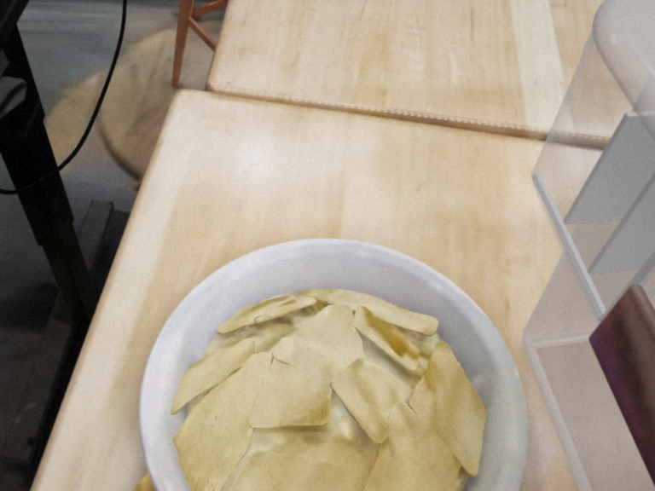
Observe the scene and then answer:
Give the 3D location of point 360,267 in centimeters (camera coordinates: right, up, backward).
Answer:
(1.4, -0.9, -28.8)

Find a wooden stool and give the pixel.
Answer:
[181,37]

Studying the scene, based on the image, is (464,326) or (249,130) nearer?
(464,326)

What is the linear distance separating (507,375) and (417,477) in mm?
55

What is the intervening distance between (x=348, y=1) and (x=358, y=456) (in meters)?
0.304

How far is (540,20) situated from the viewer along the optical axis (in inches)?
17.53

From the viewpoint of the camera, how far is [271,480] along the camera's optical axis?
225 mm

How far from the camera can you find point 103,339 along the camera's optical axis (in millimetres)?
280

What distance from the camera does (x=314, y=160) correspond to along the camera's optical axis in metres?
0.351

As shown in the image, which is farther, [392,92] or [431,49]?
[431,49]

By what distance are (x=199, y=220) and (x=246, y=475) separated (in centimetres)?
13.4

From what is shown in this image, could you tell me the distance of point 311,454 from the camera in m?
0.232

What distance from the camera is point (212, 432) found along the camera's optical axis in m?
0.235

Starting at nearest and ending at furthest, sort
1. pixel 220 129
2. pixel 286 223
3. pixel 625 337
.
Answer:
pixel 625 337 → pixel 286 223 → pixel 220 129

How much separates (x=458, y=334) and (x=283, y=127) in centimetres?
15.2

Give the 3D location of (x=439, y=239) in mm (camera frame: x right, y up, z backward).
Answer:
(53, 3, -328)

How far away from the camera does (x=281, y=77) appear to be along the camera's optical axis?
0.387m

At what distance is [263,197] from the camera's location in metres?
0.333
